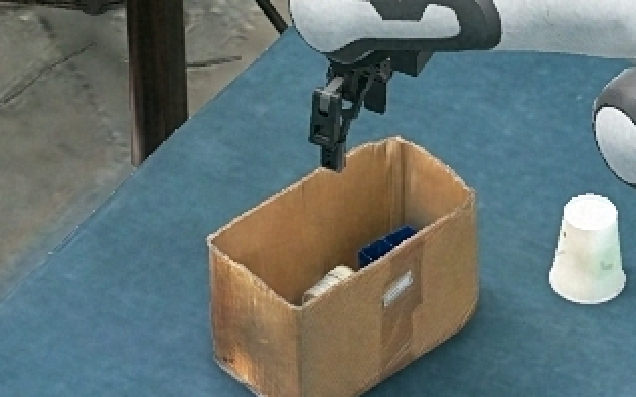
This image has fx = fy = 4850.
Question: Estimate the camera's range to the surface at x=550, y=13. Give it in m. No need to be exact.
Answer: 4.0

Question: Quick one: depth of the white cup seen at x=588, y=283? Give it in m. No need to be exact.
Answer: 4.7

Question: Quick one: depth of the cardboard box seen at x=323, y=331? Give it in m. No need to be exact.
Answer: 4.5

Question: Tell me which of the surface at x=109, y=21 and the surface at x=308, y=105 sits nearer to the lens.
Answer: surface at x=308, y=105

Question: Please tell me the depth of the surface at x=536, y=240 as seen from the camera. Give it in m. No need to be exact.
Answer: 4.8

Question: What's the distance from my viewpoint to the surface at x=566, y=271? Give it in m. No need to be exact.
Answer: 4.7

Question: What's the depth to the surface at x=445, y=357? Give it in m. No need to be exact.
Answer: 4.7

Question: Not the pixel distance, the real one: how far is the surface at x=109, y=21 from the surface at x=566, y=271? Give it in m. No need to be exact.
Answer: 1.7

